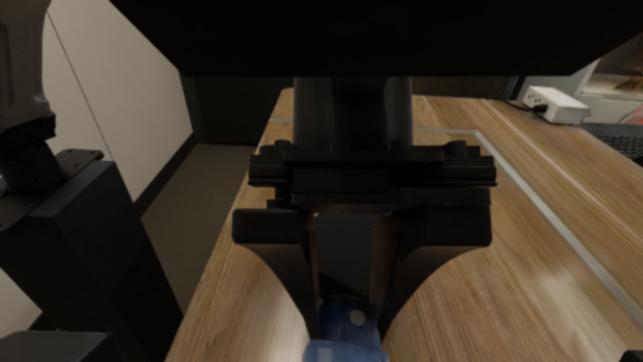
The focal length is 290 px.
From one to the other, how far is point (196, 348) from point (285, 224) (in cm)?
24.6

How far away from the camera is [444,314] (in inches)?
11.82

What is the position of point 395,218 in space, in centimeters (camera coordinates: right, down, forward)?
(3.2, 1.6, 12.7)

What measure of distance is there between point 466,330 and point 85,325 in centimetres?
66.5

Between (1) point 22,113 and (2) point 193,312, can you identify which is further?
(1) point 22,113

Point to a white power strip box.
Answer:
(570, 112)

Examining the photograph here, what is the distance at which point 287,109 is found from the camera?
2.327 ft

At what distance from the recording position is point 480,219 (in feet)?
0.281

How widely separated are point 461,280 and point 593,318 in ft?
0.423

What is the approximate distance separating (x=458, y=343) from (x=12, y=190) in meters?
0.601

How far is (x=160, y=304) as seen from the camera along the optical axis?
673 mm

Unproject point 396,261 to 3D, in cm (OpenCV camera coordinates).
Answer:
(3.1, 3.3, 11.9)

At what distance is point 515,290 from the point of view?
327 mm

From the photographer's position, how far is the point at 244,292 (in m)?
0.311

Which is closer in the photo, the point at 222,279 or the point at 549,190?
the point at 222,279

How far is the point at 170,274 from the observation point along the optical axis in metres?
1.327

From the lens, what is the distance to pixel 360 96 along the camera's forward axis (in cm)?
11.4

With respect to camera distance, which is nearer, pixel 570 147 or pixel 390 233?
pixel 390 233
